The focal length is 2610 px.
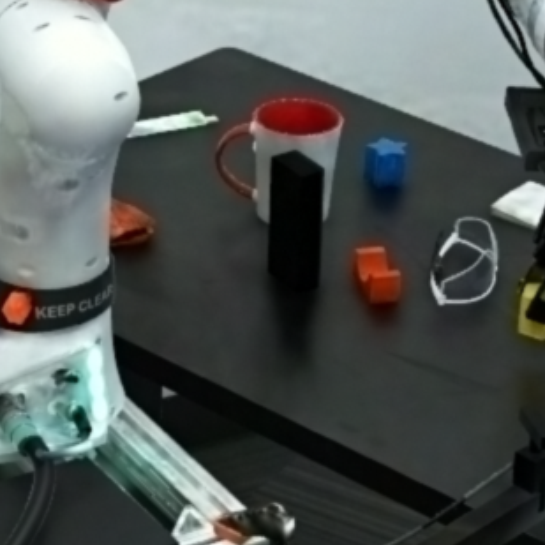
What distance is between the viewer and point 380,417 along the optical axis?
92.77 inches

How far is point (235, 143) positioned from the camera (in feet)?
9.358

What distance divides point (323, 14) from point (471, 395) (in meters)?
1.300

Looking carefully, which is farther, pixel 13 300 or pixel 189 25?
pixel 189 25

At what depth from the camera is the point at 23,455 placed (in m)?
2.173

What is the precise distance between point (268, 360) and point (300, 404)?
0.272 feet

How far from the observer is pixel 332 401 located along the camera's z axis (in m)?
2.377

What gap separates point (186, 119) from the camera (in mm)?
2887

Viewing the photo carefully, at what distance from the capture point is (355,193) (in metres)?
2.758

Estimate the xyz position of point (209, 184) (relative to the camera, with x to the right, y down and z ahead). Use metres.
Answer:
(-0.067, -0.093, 2.760)

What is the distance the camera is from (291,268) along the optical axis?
2552 millimetres

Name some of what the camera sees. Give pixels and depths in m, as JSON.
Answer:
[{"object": "black box", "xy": [300, 217], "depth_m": 2.517}]

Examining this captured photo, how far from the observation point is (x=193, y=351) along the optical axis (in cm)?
244.4

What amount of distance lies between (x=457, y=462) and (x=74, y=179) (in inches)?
17.09

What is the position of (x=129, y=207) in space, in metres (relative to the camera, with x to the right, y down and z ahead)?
(-0.145, -0.066, 2.659)

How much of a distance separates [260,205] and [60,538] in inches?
25.19
